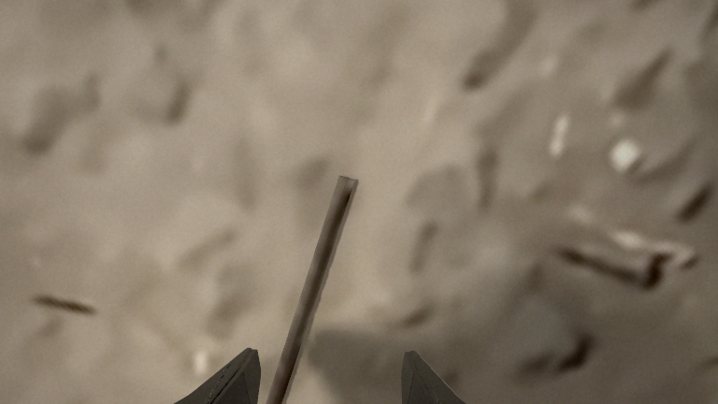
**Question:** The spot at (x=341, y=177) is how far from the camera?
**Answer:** Approximately 0.153 metres.

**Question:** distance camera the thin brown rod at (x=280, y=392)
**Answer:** Approximately 0.166 metres.

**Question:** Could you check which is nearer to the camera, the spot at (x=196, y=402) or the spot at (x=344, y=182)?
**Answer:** The spot at (x=196, y=402).

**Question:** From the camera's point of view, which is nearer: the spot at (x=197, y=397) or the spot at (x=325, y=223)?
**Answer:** The spot at (x=197, y=397).

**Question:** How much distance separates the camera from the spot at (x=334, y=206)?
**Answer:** Approximately 0.154 metres.

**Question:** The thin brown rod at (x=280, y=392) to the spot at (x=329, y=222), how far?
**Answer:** Approximately 0.056 metres.

